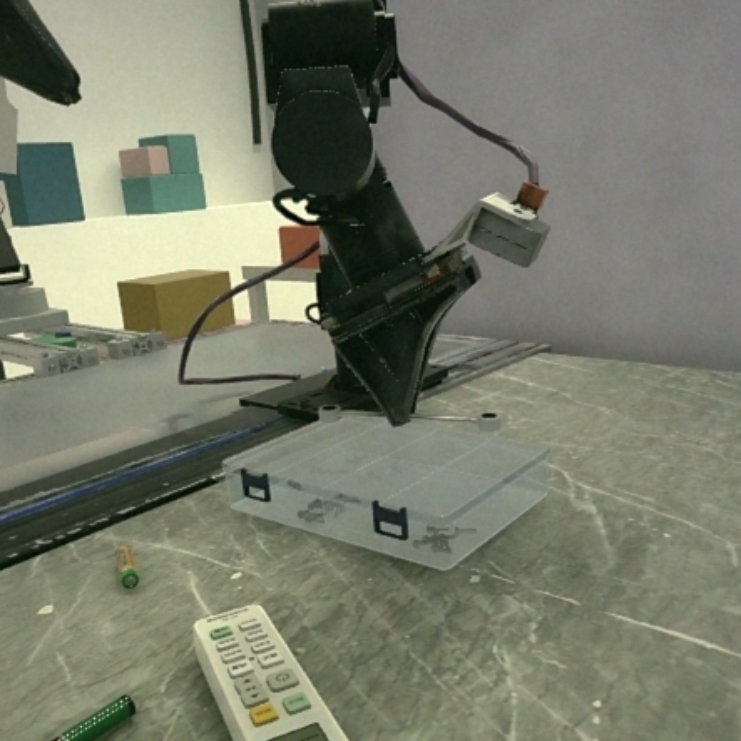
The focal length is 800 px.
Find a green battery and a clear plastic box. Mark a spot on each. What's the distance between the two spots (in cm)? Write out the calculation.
Green battery: pixel (102, 716), depth: about 34.2 cm
Clear plastic box: pixel (345, 462), depth: about 54.6 cm
Offset across the image: about 13.1 cm
Depth offset = 54.6 - 34.2 = 20.4 cm
Total distance = sqrt(offset across the image^2 + depth offset^2) = sqrt(13.1^2 + 20.4^2) = 24.2 cm
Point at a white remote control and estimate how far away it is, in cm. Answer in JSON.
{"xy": [280, 693], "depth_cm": 33.3}
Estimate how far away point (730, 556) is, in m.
0.46
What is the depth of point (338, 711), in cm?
35.0
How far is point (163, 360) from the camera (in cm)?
110.9
